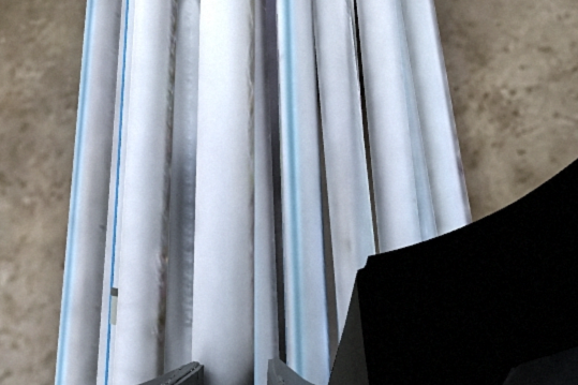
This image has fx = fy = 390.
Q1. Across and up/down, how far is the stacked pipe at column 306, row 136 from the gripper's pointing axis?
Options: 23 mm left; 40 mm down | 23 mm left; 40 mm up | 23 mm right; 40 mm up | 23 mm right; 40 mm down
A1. 23 mm right; 40 mm up

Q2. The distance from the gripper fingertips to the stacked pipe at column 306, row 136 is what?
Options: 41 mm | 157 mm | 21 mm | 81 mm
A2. 81 mm

